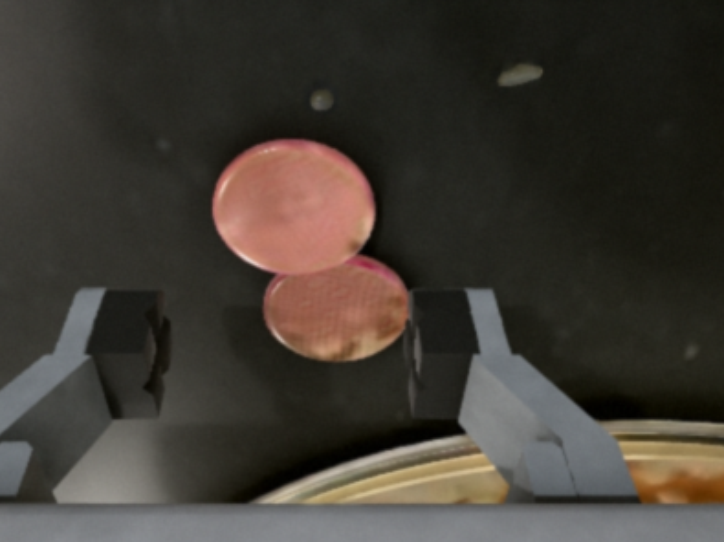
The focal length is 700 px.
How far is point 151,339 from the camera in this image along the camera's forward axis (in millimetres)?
116

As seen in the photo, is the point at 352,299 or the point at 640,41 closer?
the point at 640,41

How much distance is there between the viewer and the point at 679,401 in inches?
7.80

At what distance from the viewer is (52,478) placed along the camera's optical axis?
0.365ft

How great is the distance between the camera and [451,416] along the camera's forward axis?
125 millimetres

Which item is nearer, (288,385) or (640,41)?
(640,41)

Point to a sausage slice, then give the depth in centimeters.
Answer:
[275, 227], 14.6 centimeters

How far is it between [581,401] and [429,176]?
0.089 metres

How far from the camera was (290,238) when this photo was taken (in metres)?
0.149

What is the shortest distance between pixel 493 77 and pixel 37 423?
0.098 meters

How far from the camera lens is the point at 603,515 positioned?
8.5 cm

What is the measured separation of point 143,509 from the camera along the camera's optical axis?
0.271 feet

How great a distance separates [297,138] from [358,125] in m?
0.012

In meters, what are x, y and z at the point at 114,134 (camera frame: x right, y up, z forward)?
(-0.049, 0.027, 0.134)

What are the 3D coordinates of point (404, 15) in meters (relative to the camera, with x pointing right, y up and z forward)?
(0.007, 0.045, 0.121)

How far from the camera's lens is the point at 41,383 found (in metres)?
0.104

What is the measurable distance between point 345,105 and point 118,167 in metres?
0.049
